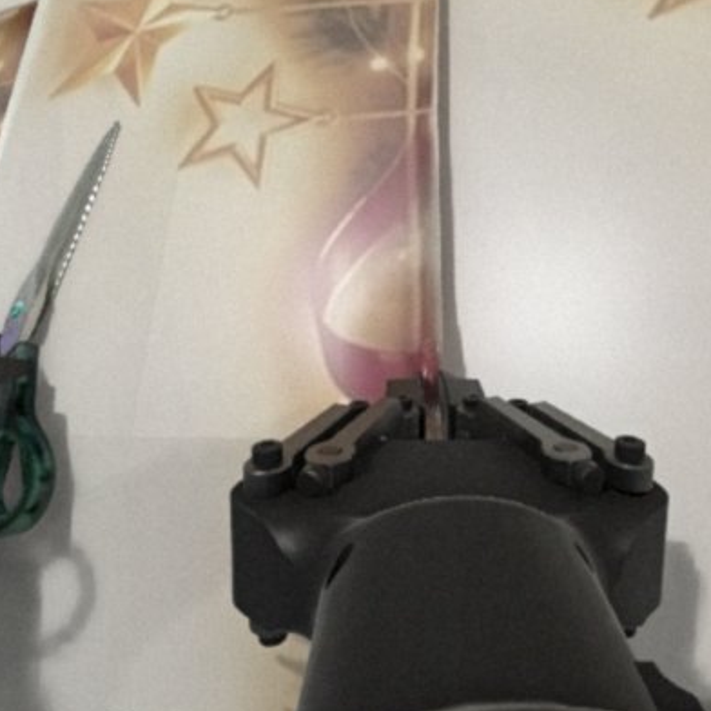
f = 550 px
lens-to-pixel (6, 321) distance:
12.2 inches
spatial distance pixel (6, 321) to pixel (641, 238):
12.5 inches
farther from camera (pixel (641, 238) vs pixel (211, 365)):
pixel (211, 365)
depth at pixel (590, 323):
9.3 inches
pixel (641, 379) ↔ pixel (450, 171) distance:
5.6 inches
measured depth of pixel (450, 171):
11.0 inches
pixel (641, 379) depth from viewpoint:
8.8 inches
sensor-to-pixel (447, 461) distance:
5.2 inches
